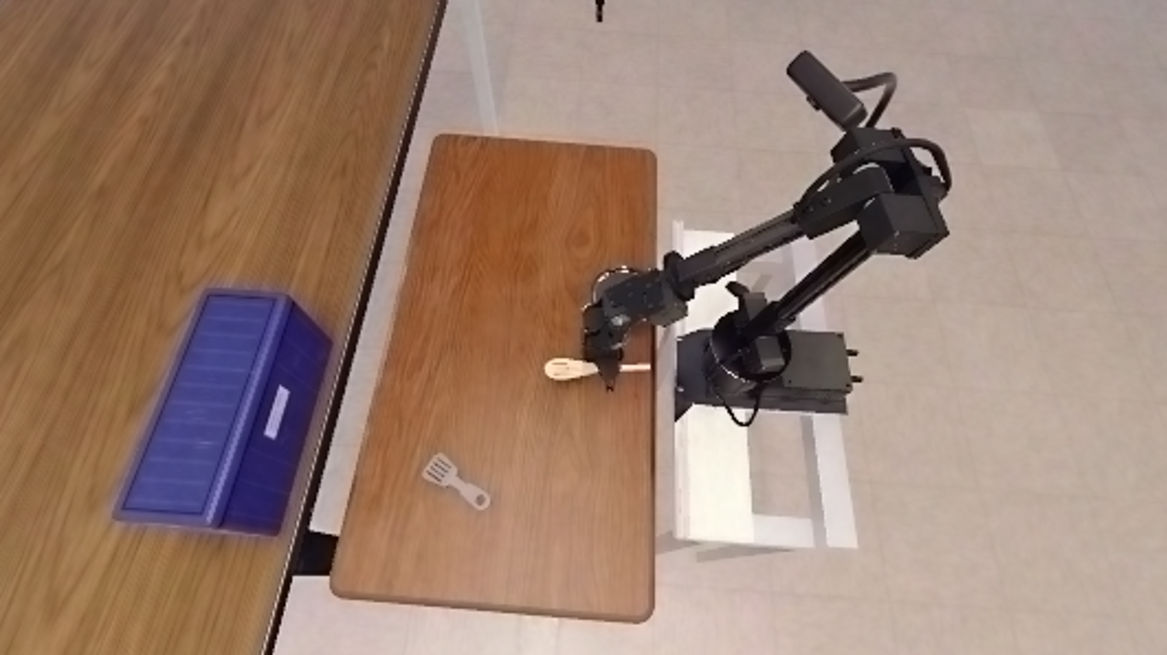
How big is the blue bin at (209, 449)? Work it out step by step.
True size: about 23.6 cm
Edge pixels: (193, 531), (261, 290)
Size in the image = sqrt((261 - 193)^2 + (531 - 290)^2) = 250 px
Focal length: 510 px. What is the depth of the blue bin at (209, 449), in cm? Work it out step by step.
Distance = focal length * true size / size in the image = 510 * 23.6 / 250 = 48.1 cm
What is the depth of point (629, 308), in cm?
50.6
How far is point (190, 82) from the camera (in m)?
0.80
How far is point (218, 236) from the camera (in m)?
0.69
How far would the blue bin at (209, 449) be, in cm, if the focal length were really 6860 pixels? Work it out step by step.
Distance = focal length * true size / size in the image = 6860 * 23.6 / 250 = 647.6 cm
